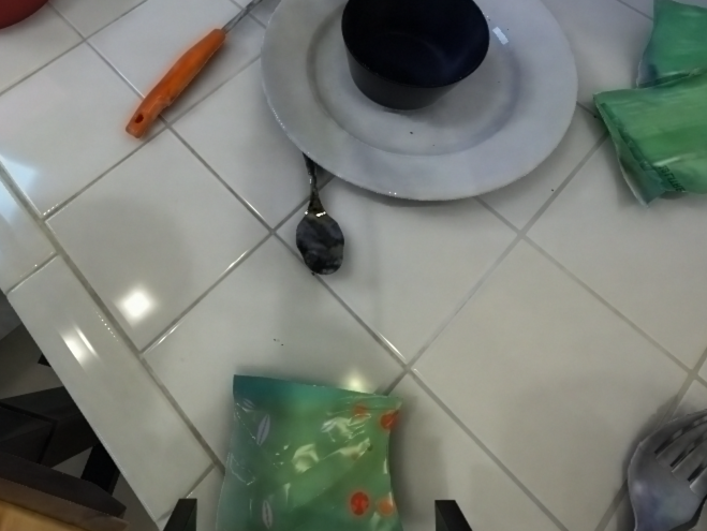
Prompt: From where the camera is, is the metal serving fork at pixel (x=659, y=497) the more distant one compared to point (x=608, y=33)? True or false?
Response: False.

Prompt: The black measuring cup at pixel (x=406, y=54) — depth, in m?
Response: Depth: 0.239 m.

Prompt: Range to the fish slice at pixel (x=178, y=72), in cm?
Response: Around 20.9 cm.

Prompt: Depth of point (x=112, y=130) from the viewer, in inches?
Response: Around 8.3 in.

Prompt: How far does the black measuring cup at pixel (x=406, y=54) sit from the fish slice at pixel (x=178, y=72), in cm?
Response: Roughly 16.5 cm in a straight line.

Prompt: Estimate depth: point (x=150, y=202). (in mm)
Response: Point (x=150, y=202) sits about 207 mm away.

